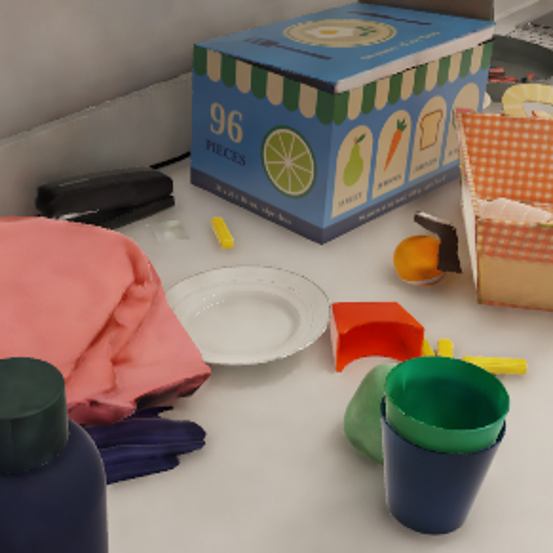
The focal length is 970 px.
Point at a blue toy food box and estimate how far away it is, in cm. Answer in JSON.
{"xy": [369, 73], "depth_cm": 93.9}
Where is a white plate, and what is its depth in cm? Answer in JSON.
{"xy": [282, 324], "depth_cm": 83.4}
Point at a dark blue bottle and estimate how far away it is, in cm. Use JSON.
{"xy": [33, 510], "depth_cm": 39.1}
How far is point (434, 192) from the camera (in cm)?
110.6
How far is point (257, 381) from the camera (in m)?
0.778
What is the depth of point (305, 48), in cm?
100.6
